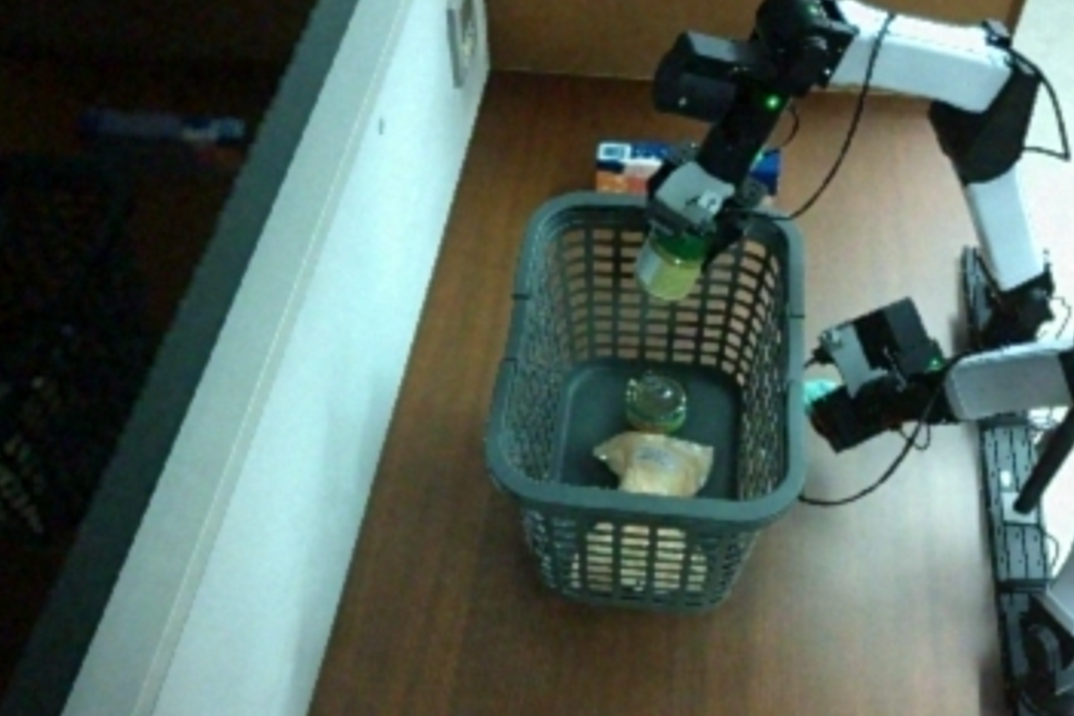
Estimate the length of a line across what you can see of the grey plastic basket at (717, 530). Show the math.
Real size ≈ 30.4 cm
Opposite edges: (492, 386), (804, 418)
Size in pixels = √((804 − 492)² + (418 − 386)²) = 314 px
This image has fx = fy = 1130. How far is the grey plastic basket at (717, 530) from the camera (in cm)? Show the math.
Depth = focal length × real size / size in pixels = 1130 × 30.4 / 314 = 109.4 cm
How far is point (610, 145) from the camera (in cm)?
165.3
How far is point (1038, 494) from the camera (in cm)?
127.2
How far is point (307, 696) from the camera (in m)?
1.223
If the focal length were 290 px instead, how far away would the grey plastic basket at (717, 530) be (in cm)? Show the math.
Depth = focal length × real size / size in pixels = 290 × 30.4 / 314 = 28.1 cm
